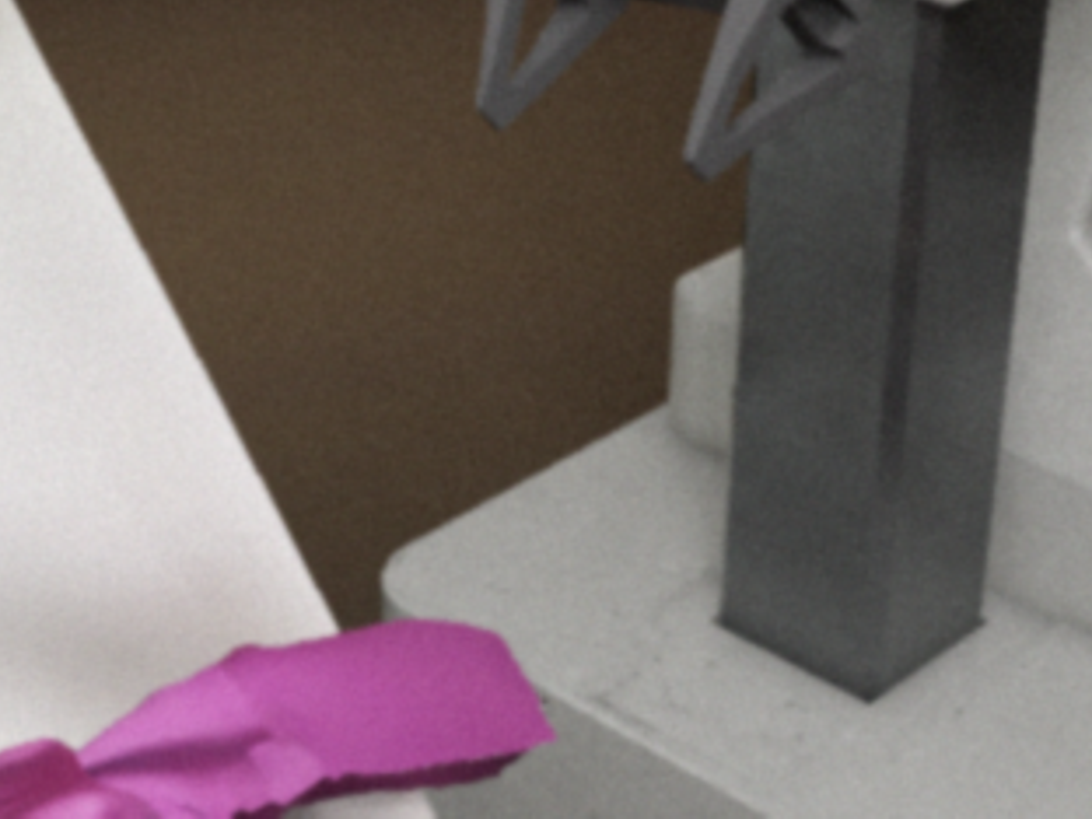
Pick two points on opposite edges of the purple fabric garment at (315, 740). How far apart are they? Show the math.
True size ≈ 4.9 cm
Edges: (298, 640), (326, 800)
Size in the image = √((326 − 298)² + (800 − 640)²) = 162 px
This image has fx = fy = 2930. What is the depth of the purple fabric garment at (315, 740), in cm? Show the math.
Depth = focal length × true size / size in the image = 2930 × 4.9 / 162 = 88.6 cm
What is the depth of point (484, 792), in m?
1.812
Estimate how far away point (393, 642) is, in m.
0.885
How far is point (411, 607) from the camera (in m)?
1.811
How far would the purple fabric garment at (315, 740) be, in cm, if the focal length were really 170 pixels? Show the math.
Depth = focal length × true size / size in the image = 170 × 4.9 / 162 = 5.1 cm
